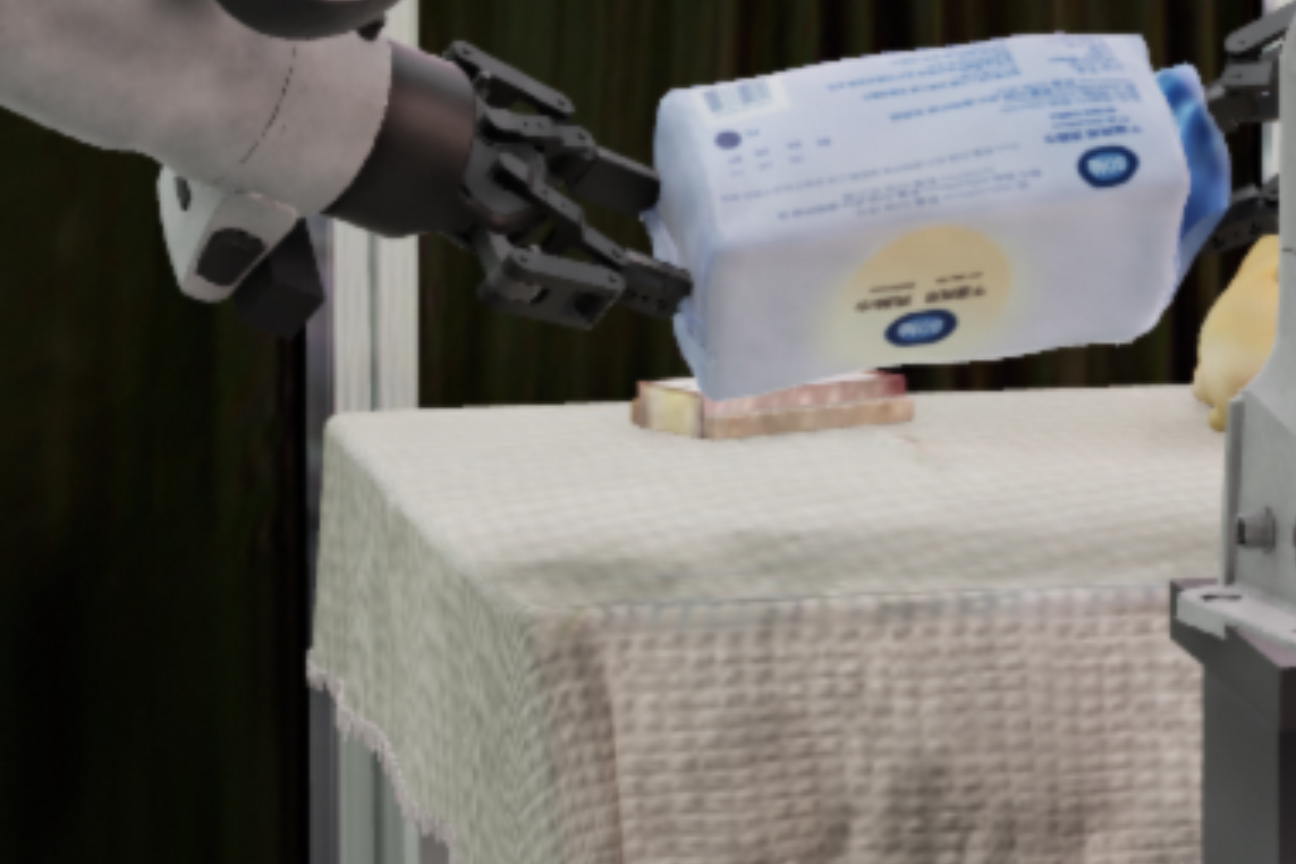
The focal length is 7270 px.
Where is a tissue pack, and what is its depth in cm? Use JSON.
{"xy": [926, 158], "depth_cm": 296.4}
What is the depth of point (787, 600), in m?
2.892
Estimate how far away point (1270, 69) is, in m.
3.045
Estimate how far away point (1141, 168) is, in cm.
296.6
